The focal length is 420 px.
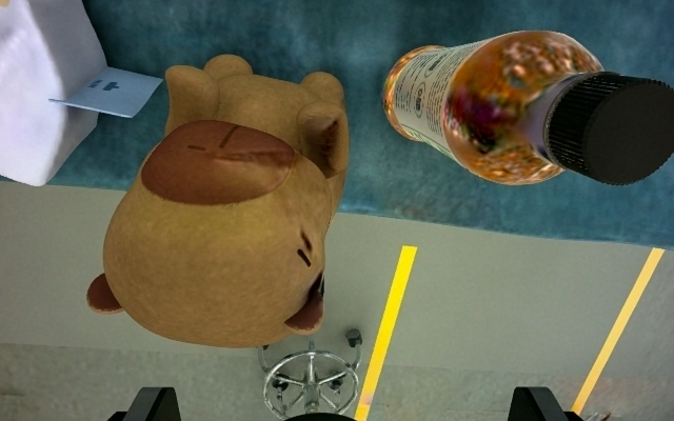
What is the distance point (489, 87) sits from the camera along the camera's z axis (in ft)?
0.507

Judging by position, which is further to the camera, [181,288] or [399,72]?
[399,72]

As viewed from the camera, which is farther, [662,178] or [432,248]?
[432,248]

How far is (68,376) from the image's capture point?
1.260m

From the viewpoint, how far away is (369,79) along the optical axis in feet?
1.023

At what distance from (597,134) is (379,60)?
215 millimetres

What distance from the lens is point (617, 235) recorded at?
1.260ft

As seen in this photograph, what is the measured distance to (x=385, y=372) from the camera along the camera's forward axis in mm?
1377

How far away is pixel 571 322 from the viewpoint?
1378 millimetres

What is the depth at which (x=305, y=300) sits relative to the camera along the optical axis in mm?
191

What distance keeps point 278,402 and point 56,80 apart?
121.4 cm

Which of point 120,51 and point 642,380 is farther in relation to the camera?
point 642,380

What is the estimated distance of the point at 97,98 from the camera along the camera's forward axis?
0.216m

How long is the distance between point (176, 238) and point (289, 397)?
1.371 m

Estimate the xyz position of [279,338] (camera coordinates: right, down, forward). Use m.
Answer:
(-0.027, 0.059, 0.195)

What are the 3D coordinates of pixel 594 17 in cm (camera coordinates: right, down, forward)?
(19.1, -14.3, 31.1)

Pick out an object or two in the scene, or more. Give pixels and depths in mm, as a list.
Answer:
- bottle (484,111): 156 mm
- brown plush toy (232,208): 153 mm
- stool (355,339): 1260 mm

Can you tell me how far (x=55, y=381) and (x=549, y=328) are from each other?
5.091 ft
